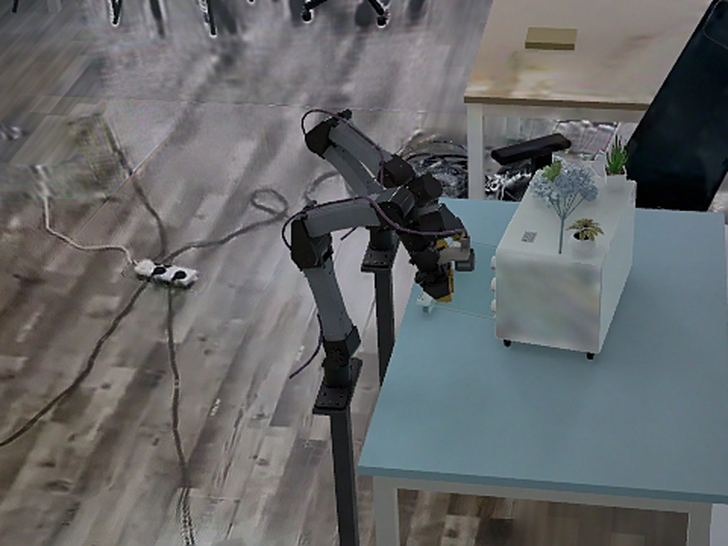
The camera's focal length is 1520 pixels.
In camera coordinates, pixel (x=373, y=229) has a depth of 4.0m.
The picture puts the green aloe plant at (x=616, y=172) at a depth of 3.8m.
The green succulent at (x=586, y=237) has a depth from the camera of 3.5m.
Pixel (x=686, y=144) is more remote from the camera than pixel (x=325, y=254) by 1.2m.
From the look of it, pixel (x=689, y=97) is 4.7m from the camera.
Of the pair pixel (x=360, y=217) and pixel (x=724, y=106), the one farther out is pixel (x=724, y=106).
